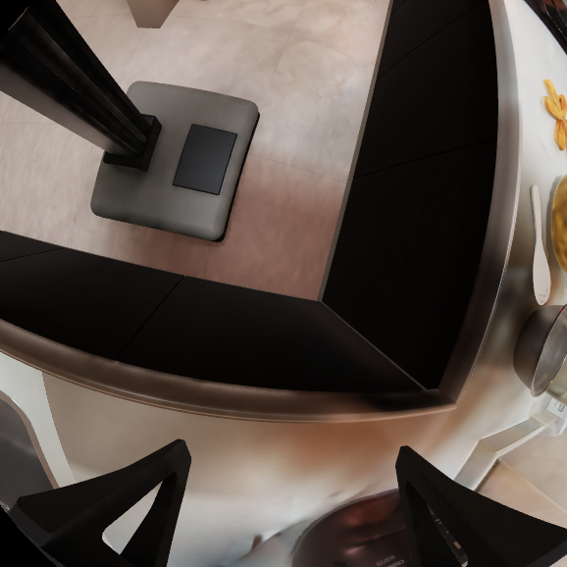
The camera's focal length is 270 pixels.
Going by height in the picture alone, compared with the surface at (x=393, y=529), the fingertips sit higher.
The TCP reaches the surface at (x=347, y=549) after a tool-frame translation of 6cm right, 32cm down and 7cm forward.
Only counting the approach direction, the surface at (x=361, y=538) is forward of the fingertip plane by 8cm.
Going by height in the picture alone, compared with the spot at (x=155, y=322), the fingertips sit lower.
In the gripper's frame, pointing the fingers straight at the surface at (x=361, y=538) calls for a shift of 8cm right and 31cm down.
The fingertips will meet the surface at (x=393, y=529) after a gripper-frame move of 12cm right, 31cm down and 9cm forward.
